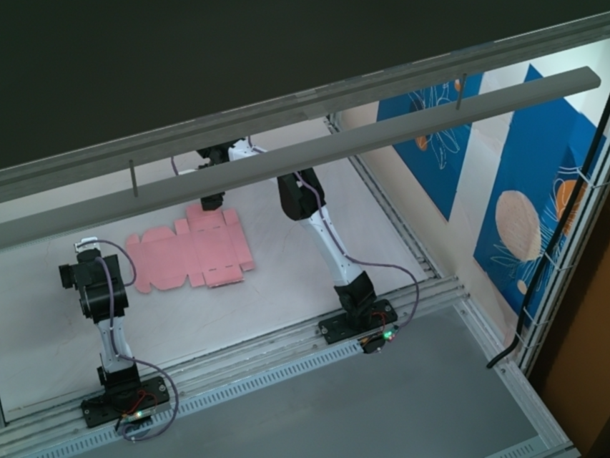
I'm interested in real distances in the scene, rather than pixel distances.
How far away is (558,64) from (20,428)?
142.2 centimetres

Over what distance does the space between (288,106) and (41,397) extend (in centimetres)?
115.1

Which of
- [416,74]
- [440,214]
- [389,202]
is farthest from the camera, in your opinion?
[389,202]

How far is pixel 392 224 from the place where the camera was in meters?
2.45

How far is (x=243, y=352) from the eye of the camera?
2153 mm

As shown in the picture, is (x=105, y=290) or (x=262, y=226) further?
(x=262, y=226)

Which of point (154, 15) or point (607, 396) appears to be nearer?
point (154, 15)

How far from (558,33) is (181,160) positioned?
1428 millimetres

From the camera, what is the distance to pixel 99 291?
1.74m

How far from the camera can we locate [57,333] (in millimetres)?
2157

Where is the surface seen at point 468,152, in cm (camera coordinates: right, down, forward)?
(39.5, -18.4, 209.0)

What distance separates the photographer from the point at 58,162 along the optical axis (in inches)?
45.27

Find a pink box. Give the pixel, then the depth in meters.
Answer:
(154, 266), 2.310 meters

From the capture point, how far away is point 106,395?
2032 mm

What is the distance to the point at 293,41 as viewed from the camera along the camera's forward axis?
1338 mm

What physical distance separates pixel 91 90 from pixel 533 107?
956 millimetres

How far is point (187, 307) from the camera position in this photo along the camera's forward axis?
2.23 metres

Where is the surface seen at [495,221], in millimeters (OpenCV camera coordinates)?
(453, -18, 2067)
